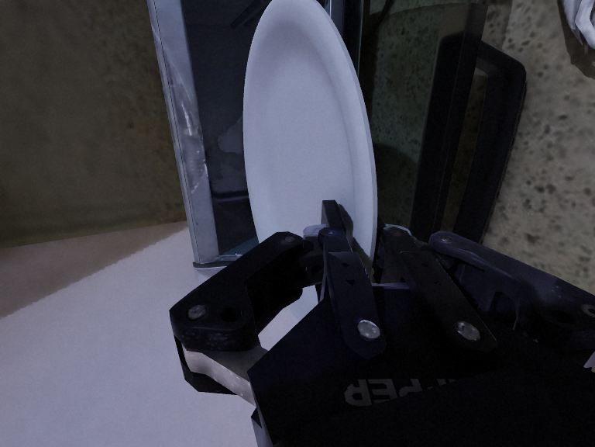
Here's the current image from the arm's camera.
Query: Looking at this photo, is the spot at (x=517, y=176) or the spot at (x=360, y=252) farther from where the picture was taken? Tell me briefly.
Result: Farther: the spot at (x=517, y=176)
Query: Looking at this photo, is the spot at (x=419, y=346) or the spot at (x=198, y=62) farther from where the picture was taken? Tell me briefly.
Result: Farther: the spot at (x=198, y=62)
Query: Looking at this photo, is the spot at (x=568, y=213) or the spot at (x=339, y=56) farther from where the picture was taken? Tell me briefly.
Result: Farther: the spot at (x=568, y=213)
Query: Camera-to-spot at (x=213, y=4) range? Tell me briefly.
Result: Somewhere near 31.8 cm.
